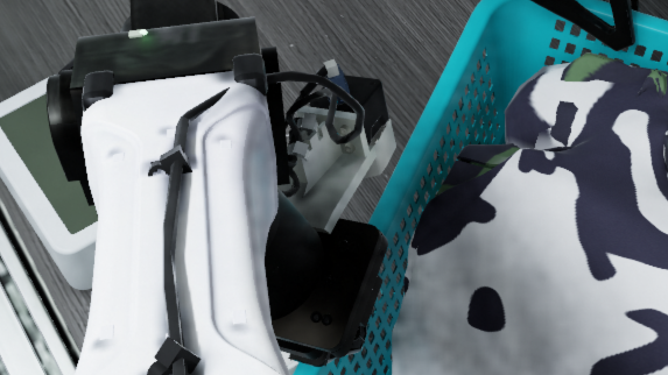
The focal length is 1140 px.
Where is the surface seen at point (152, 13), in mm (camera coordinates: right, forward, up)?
(-80, 501, 76)

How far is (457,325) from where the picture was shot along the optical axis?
62.0 cm

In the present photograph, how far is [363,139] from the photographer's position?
1.922 ft

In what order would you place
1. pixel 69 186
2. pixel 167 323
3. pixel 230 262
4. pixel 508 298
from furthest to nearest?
pixel 69 186 → pixel 508 298 → pixel 230 262 → pixel 167 323

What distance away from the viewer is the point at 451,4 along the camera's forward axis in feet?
2.887

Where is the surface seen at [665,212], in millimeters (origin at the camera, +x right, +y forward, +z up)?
(186, 651, -14)

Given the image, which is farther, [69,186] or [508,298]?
[69,186]

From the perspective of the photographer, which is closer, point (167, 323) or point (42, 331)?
point (167, 323)

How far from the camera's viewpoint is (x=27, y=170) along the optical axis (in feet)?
2.426

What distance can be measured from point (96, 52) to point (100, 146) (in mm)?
61

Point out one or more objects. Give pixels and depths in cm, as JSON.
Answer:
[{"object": "white patterned cloth", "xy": [611, 328], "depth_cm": 60.1}]

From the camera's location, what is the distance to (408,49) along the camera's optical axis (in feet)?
2.814

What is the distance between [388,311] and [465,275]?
6.7 cm

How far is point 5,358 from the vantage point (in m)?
0.729

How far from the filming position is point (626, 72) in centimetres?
74.2

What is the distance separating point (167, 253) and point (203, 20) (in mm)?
222

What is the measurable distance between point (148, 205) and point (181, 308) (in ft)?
0.164

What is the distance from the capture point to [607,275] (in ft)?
2.047
